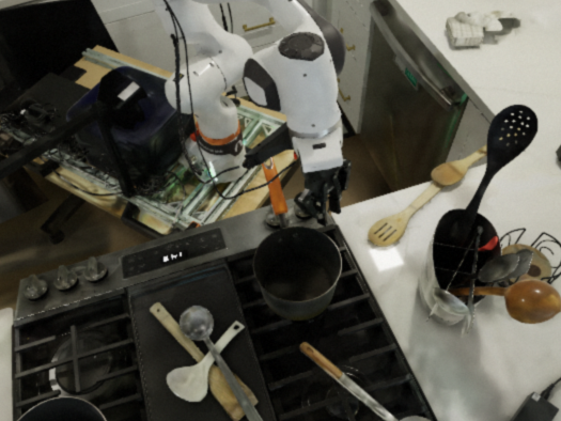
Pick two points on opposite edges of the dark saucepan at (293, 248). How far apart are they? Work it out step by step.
True size ≈ 15.5 cm
Edge pixels: (257, 280), (316, 229)
Apparent size = sqrt((316 - 257)^2 + (280 - 229)^2) = 78 px
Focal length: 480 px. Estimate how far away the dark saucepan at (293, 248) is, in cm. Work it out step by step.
Depth = focal length * true size / apparent size = 480 * 15.5 / 78 = 95.4 cm
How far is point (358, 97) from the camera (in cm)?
215.6
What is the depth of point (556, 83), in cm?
127.5
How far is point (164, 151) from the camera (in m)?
1.408
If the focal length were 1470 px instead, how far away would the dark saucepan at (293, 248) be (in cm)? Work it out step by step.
Depth = focal length * true size / apparent size = 1470 * 15.5 / 78 = 292.1 cm
